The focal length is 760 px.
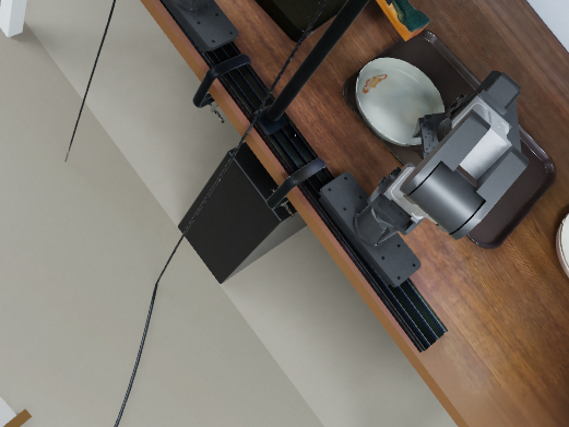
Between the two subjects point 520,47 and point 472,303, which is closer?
point 472,303

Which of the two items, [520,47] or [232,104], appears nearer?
[232,104]

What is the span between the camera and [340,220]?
1235mm

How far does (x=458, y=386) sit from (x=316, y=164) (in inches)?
16.78

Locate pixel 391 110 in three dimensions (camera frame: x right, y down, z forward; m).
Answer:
(0.197, -0.189, 1.405)

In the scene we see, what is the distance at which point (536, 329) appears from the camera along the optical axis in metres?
1.34

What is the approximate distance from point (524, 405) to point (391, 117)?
551mm

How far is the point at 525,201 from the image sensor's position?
4.750 feet

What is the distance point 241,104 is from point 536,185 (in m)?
0.61

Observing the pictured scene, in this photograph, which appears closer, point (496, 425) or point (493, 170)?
point (493, 170)

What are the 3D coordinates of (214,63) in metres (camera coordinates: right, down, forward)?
(-0.117, -0.250, 1.280)

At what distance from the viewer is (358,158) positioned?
52.72 inches

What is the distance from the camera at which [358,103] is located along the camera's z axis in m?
1.36

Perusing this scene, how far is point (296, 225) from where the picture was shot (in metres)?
1.92

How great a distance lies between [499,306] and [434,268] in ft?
0.45

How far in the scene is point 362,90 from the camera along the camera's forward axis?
139.7cm

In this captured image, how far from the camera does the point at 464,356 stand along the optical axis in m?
1.26
